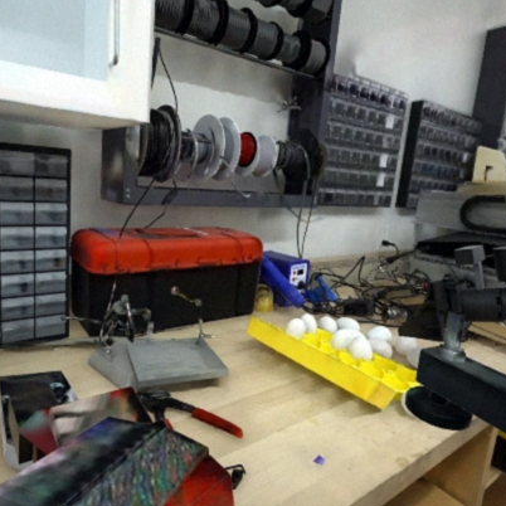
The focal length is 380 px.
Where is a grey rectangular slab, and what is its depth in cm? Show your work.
Location: (173, 368)
Edges: (131, 366), (217, 355)
Apparent span = √((217 − 131)² + (366 − 355)²) = 87 px
Physical span ≈ 15.9 cm
Distance from the camera = focal length × physical span ÷ apparent span = 380 × 15.9 ÷ 87 = 69.4 cm
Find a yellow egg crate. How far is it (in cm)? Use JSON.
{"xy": [393, 380], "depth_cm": 69.7}
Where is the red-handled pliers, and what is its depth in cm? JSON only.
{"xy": [146, 398], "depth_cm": 60.0}
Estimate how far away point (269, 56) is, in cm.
106.0
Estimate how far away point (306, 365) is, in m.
0.672
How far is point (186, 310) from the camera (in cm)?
91.7
